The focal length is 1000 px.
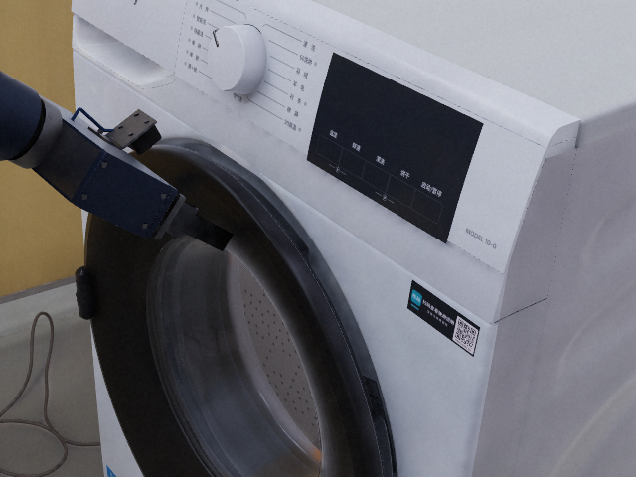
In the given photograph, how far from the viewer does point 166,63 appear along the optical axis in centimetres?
90.5

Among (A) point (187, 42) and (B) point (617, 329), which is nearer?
(B) point (617, 329)

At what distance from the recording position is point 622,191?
0.688 metres

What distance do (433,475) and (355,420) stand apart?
7.1 centimetres

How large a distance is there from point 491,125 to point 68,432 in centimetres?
113.9

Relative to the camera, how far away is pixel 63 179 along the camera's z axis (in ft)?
2.290

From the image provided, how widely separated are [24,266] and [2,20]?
449mm

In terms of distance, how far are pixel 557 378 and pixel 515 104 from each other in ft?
0.751

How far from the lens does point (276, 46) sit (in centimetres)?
78.8

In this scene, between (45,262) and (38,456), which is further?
(45,262)

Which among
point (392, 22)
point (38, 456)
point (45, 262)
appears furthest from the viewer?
point (45, 262)

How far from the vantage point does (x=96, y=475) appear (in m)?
1.509

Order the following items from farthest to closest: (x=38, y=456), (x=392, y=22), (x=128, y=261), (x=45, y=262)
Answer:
(x=45, y=262)
(x=38, y=456)
(x=128, y=261)
(x=392, y=22)

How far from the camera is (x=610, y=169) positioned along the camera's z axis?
665 mm

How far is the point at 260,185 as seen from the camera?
0.858 metres

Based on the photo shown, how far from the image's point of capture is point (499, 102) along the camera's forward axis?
2.097ft

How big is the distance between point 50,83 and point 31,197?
204 mm

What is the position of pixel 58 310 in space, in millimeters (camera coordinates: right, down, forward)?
(-483, 134, 1867)

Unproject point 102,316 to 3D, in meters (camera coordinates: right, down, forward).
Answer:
(-0.238, 0.086, 1.110)

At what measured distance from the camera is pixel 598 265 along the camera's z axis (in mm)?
718

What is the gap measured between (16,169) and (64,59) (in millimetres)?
201

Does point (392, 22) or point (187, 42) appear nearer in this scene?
point (392, 22)

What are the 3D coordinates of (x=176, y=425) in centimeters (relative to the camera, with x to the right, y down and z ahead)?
(-15.4, 20.4, 109.4)
